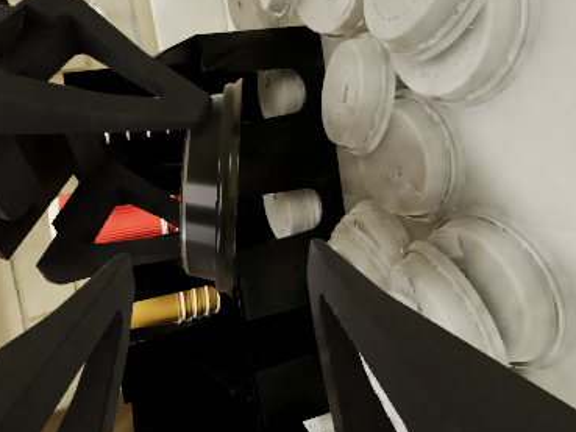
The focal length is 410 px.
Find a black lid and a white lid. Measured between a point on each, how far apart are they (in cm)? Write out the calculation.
Black lid: pixel (199, 191), depth: about 12.6 cm
White lid: pixel (417, 133), depth: about 22.4 cm
Gap in the image plane: about 11.4 cm
Depth gap = 22.4 - 12.6 = 9.8 cm
Straight-line distance = sqrt(gap in the image plane^2 + depth gap^2) = sqrt(11.4^2 + 9.8^2) = 15.0 cm
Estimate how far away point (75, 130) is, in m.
0.127
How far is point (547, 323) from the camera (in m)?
0.180
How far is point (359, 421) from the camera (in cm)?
8.8
